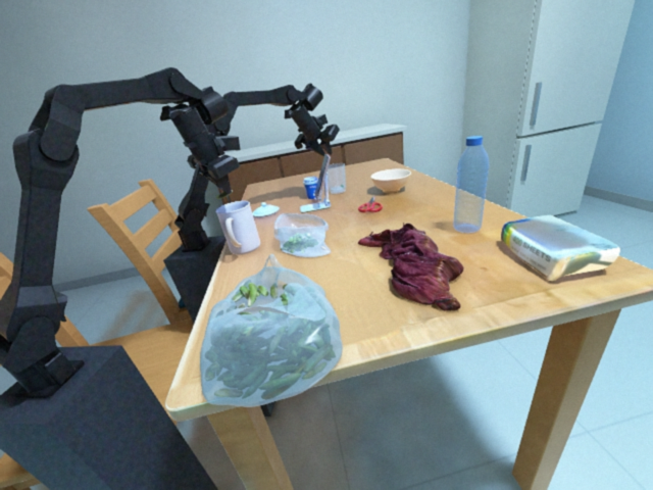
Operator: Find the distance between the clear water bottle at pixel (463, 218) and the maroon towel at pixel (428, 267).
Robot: around 24.1 cm
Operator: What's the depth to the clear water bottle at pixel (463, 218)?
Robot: around 66.0 cm
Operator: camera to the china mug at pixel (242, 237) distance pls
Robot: around 73.6 cm
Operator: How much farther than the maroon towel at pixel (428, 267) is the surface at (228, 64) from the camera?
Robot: around 141.2 cm
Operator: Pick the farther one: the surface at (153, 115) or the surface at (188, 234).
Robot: the surface at (153, 115)
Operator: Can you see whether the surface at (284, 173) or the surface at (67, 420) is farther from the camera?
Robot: the surface at (284, 173)
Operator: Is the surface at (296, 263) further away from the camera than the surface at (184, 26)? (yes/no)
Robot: no
